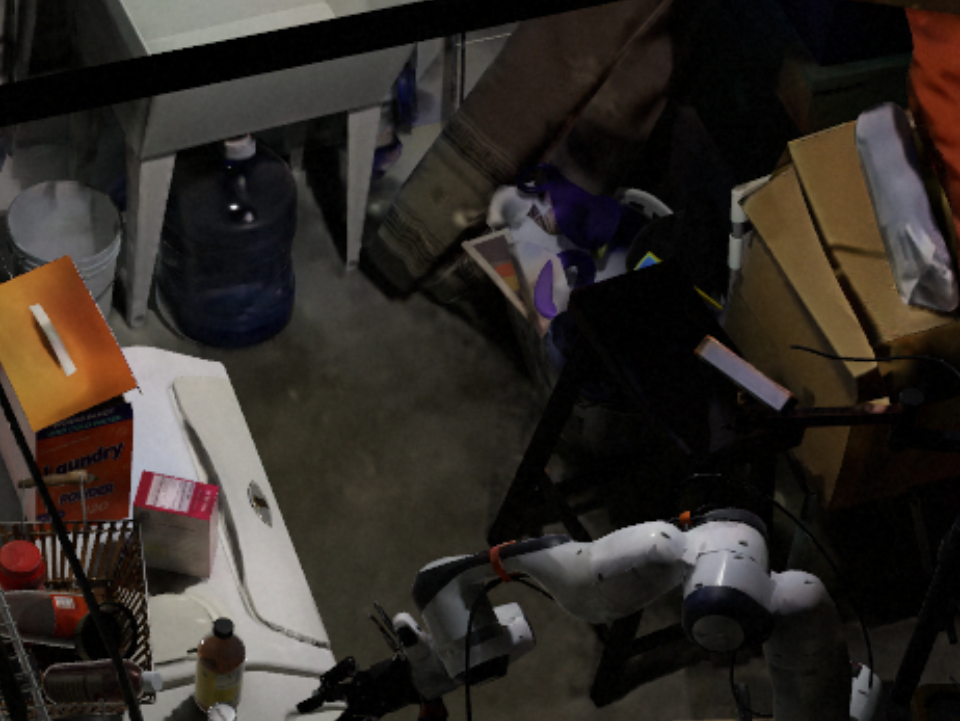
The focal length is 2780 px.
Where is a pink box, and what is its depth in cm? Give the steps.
Location: (177, 537)
Edges: (133, 515), (217, 533)
Apparent size = sqrt((217 - 133)**2 + (533 - 515)**2) = 86 px
Actual size ~ 13.5 cm
Distance = focal length * actual size / apparent size = 2780 * 13.5 / 86 = 436.4 cm
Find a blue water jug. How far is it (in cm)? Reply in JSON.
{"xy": [244, 183], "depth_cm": 557.7}
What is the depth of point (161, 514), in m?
4.165
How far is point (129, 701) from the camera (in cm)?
205.3
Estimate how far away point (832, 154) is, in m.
5.057
